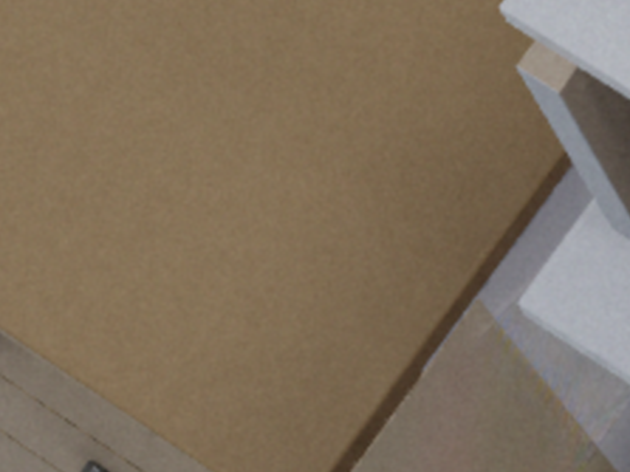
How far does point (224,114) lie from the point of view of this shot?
The image puts point (224,114) at a depth of 2.33 m.

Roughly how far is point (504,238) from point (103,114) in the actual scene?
In the real scene, point (504,238) and point (103,114) are separated by 0.15 m, point to point.

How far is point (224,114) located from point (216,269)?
Going straight from point (224,114) to point (216,269) covers 0.05 m.

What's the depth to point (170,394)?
The distance from the camera to point (170,394) is 2.30 m.

